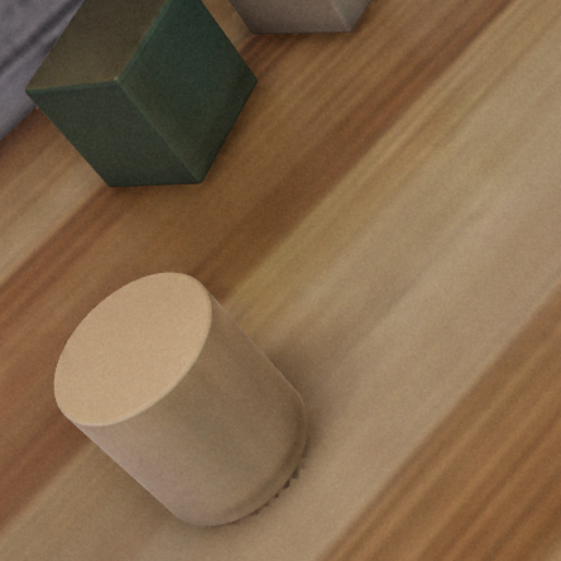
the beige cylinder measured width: 3 centimetres
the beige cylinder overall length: 4 centimetres
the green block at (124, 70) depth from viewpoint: 25 centimetres
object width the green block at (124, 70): 4 centimetres
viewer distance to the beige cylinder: 19 centimetres
